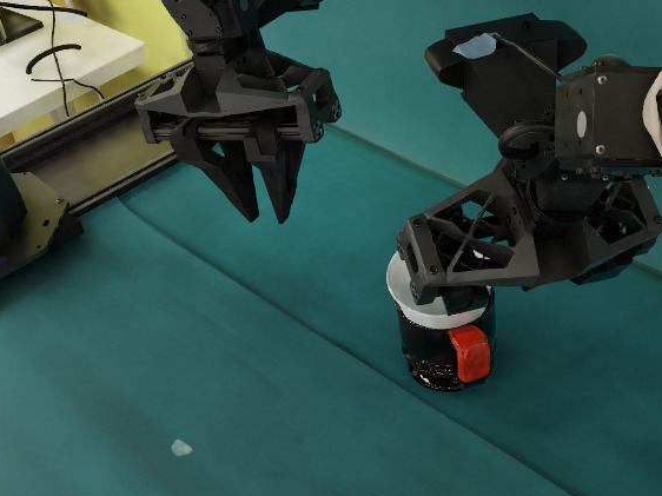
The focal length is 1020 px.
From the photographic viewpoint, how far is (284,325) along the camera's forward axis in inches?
34.01

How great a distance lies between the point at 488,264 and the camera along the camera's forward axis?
1.976 feet

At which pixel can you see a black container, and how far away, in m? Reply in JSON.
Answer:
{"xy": [439, 366], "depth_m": 0.755}

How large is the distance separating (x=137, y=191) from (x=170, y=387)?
0.313 m

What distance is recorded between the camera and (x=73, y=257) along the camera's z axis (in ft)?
3.253

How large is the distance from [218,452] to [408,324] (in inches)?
6.69

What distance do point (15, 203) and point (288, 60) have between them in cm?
39.4

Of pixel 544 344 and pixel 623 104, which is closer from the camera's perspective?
pixel 623 104

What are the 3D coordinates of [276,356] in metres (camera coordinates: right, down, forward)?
(-0.045, 0.089, 0.834)

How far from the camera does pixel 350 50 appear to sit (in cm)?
105.9

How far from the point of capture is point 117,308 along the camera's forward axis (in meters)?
0.916

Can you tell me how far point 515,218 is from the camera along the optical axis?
1.918 feet

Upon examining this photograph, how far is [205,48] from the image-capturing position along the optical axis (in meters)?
0.705

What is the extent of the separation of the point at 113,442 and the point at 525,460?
309mm

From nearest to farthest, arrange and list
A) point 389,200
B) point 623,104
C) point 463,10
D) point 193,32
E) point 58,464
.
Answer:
point 623,104
point 193,32
point 58,464
point 463,10
point 389,200

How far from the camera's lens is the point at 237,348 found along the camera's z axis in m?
0.848

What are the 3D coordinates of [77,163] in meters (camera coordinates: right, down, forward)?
(-0.289, -0.097, 1.156)

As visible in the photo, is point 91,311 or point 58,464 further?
point 91,311
